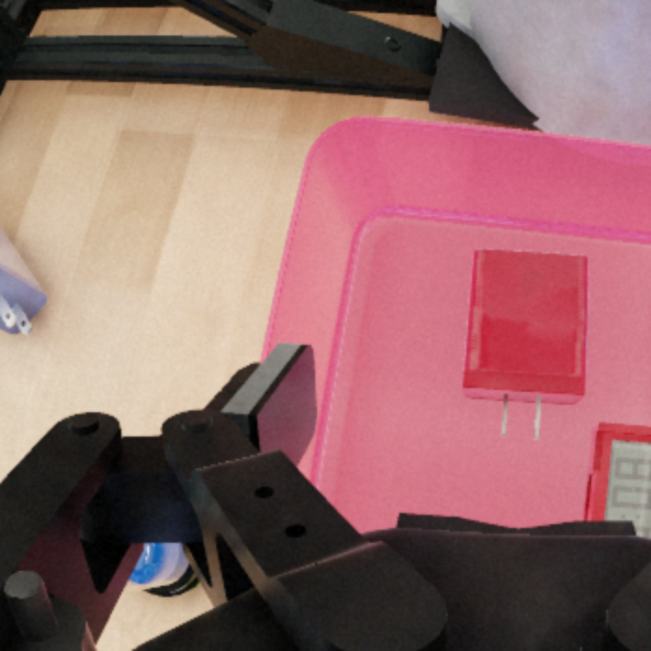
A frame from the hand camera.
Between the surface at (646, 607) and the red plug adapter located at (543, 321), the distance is 202 millimetres.
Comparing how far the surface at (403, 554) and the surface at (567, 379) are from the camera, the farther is the surface at (567, 379).
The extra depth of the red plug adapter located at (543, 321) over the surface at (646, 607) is 193 millimetres.
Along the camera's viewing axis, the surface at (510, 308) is 252 millimetres out.
